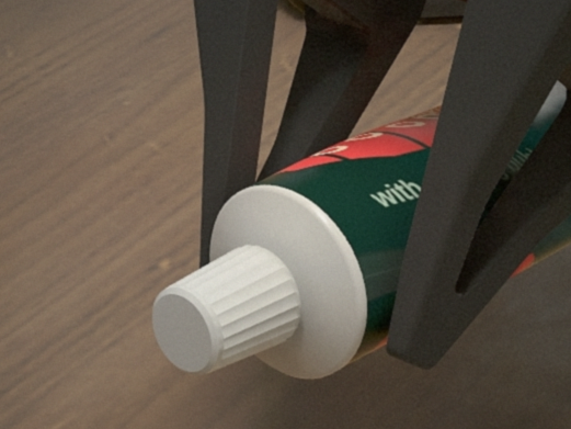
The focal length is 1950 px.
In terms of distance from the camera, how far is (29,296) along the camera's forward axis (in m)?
0.495

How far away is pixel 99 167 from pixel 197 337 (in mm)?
227

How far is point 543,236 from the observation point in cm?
36.2

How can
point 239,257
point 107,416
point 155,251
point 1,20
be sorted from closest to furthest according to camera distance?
point 239,257 < point 107,416 < point 155,251 < point 1,20

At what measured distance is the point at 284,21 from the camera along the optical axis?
2.112 feet

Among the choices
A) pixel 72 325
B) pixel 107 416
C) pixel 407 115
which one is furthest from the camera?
pixel 407 115

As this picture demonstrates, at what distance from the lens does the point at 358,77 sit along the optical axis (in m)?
0.393

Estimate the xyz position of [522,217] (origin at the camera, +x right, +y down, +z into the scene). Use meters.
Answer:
(0.044, 0.001, 0.357)

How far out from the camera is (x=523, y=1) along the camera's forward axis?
32.2 cm

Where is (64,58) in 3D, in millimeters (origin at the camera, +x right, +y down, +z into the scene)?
(-70, -49, 620)

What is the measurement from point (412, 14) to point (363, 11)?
19mm

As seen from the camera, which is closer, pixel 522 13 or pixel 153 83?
pixel 522 13

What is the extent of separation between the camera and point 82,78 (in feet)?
1.991

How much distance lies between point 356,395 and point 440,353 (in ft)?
0.337

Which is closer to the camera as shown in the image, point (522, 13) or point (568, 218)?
point (522, 13)

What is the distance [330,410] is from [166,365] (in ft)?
0.143

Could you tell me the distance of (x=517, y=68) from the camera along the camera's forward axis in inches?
12.75

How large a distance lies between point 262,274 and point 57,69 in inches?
11.23

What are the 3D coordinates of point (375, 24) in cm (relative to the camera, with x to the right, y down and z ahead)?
(1.8, -3.8, 39.3)

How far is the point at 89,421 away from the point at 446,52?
22.3 cm

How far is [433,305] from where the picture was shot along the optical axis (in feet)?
1.129

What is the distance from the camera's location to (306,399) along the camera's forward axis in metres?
0.454

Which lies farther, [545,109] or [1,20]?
[1,20]
